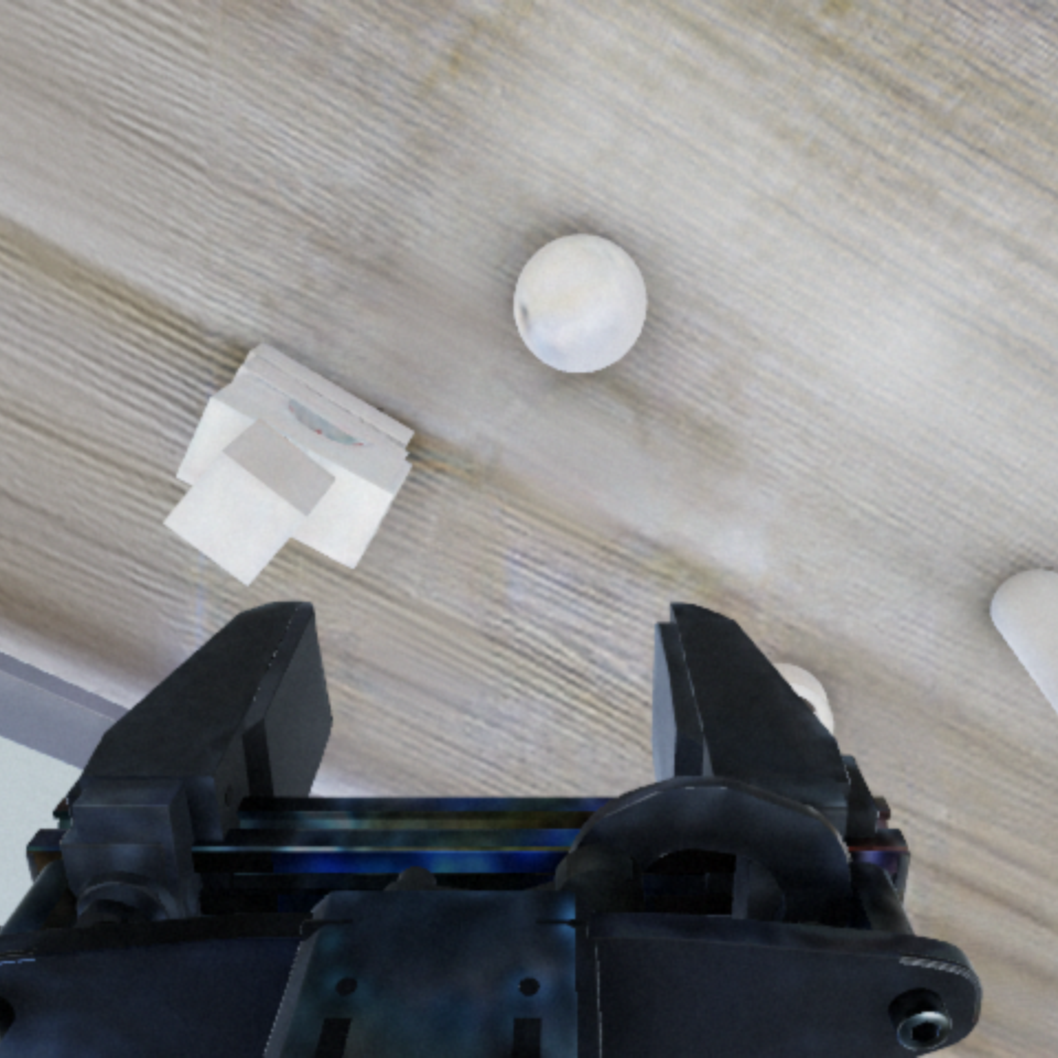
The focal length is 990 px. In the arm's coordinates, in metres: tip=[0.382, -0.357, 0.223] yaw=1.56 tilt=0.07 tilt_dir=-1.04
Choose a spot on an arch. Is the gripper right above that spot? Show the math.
Arch: at (355, 468)
Going straight down, the gripper lands at: (561, 364)
Offset right in the image ~ -0.060 m
Offset up in the image ~ -0.020 m
Image right, in the arm's axes = (cos(yaw), sin(yaw)) = (cos(1.56), sin(1.56)) = (0.011, 1.000)
Image up, in the arm's axes = (-sin(yaw), cos(yaw)) = (-1.000, 0.011)
Move = offset right * image right + offset up * image up = -0.060 * (0.011, 1.000) + (-0.020) * (-1.000, 0.011) = (0.019, -0.060) m
Goal = tip + move = (0.382, -0.357) + (0.019, -0.060) = (0.401, -0.417) m
Length of the move = sqrt(0.019**2 + (-0.060)**2) = 0.063 m
Lined up (within 0.02 m)? 0.063 >= 0.02, so no
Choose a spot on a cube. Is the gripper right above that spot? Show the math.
Cube: at (232, 501)
Going straight down, the gripper lands at: (561, 364)
Offset right in the image ~ -0.085 m
Offset up in the image ~ -0.017 m
Image right, in the arm's axes = (cos(yaw), sin(yaw)) = (cos(1.56), sin(1.56)) = (0.011, 1.000)
Image up, in the arm's axes = (-sin(yaw), cos(yaw)) = (-1.000, 0.011)
Move = offset right * image right + offset up * image up = -0.085 * (0.011, 1.000) + (-0.017) * (-1.000, 0.011) = (0.016, -0.085) m
Goal = tip + move = (0.382, -0.357) + (0.016, -0.085) = (0.398, -0.442) m
Length of the move = sqrt(0.016**2 + (-0.085)**2) = 0.086 m
Lined up (within 0.02 m)? 0.086 >= 0.02, so no
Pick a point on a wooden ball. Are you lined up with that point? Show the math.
Wooden ball: at (585, 329)
Going straight down, the gripper lands at: (561, 364)
Offset right in the image ~ 0.010 m
Offset up in the image ~ 0.021 m
Image right, in the arm's axes = (cos(yaw), sin(yaw)) = (cos(1.56), sin(1.56)) = (0.011, 1.000)
Image up, in the arm's axes = (-sin(yaw), cos(yaw)) = (-1.000, 0.011)
Move = offset right * image right + offset up * image up = 0.010 * (0.011, 1.000) + 0.021 * (-1.000, 0.011) = (-0.021, 0.010) m
Goal = tip + move = (0.382, -0.357) + (-0.021, 0.010) = (0.361, -0.347) m
Length of the move = sqrt((-0.021)**2 + 0.010**2) = 0.023 m
Lined up (within 0.02 m)? 0.023 >= 0.02, so no
